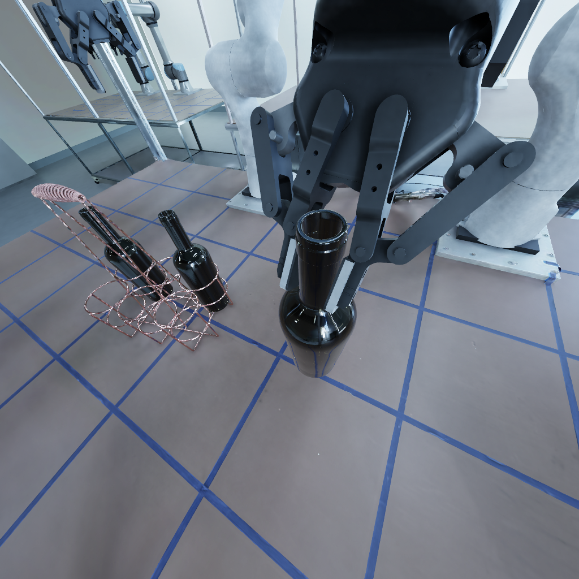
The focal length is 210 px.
**Question:** Estimate depth: the copper wire wine basket at <60, 195>. Use m.
**Answer:** The camera is 0.268 meters from the copper wire wine basket at <60, 195>.

**Question:** Using depth, how far is the black wine bottle at <203, 268> from the copper wire wine basket at <60, 195> (m)?
**Answer:** About 0.208 meters.

**Question:** How far into the scene is the black wine bottle at <203, 268>, counting from the camera (m)?
**Answer:** 0.411 meters, roughly.

